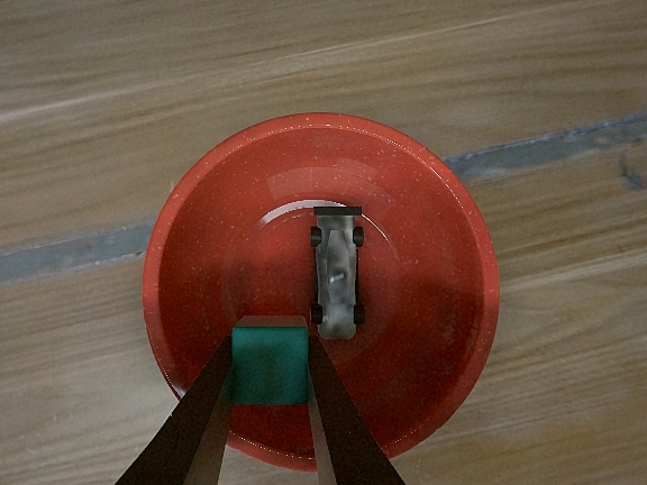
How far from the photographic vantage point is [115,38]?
0.674 feet

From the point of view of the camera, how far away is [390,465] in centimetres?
7.9

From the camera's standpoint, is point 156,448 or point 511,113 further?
point 511,113

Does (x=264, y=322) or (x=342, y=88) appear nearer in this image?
(x=264, y=322)

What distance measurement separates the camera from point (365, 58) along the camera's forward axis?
0.22m

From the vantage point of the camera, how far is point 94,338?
0.19 meters

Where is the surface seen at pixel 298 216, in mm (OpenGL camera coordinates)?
(-17, 16, -203)

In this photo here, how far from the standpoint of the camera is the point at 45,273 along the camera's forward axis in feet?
0.62

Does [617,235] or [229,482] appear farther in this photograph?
[617,235]

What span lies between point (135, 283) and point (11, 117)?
5.37 inches

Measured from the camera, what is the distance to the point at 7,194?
0.19 metres

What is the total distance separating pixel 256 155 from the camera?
0.17m

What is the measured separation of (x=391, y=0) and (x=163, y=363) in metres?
0.26

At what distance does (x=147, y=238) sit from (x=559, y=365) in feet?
0.87

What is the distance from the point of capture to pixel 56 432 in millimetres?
183

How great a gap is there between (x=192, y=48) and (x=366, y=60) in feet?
0.38

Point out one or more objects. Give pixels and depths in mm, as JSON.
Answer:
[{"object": "small green cube", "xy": [283, 340], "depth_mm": 108}]

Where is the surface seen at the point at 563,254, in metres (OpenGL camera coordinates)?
(0.148, -0.007, -0.224)
